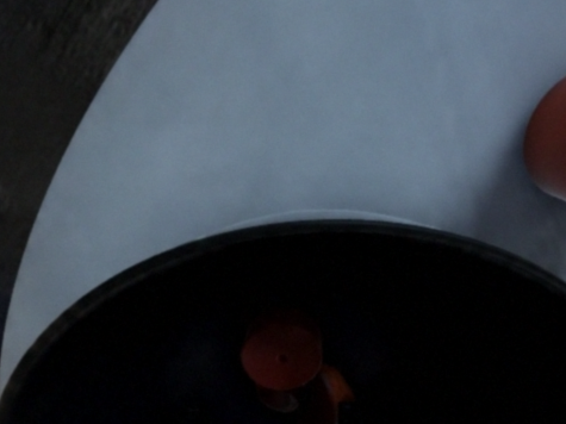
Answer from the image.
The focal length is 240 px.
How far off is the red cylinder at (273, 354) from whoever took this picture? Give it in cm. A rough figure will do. 11 cm.
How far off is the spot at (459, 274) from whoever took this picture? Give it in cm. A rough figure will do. 8 cm.
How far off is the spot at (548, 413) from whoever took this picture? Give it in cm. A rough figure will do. 7 cm.
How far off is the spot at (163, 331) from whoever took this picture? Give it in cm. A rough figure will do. 11 cm.
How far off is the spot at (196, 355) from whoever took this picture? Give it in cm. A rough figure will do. 12 cm.
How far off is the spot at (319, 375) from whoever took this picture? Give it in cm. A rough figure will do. 12 cm.
